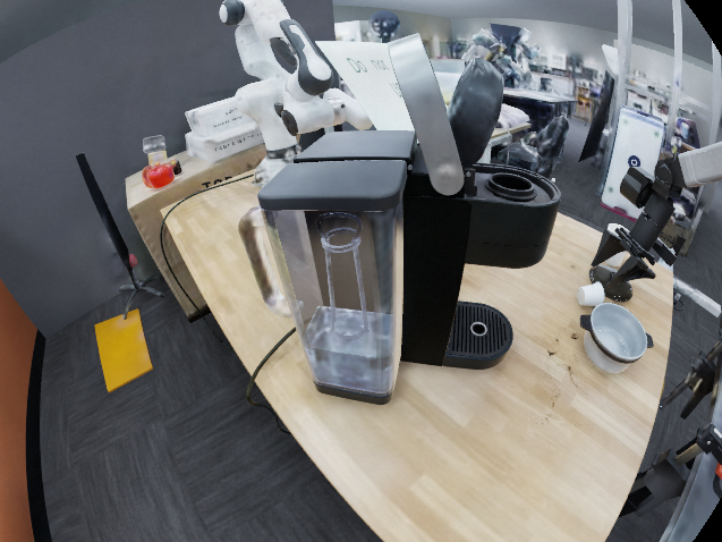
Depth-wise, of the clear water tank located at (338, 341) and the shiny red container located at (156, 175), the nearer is the clear water tank.
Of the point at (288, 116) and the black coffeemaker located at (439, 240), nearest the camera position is the black coffeemaker located at (439, 240).
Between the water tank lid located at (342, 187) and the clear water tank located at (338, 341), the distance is 17.5 centimeters.
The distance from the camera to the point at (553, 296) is 54.0 centimeters.
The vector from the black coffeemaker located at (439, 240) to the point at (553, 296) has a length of 38.9 centimeters.
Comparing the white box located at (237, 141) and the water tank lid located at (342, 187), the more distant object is the white box.
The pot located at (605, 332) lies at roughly 44.9 centimeters from the camera.
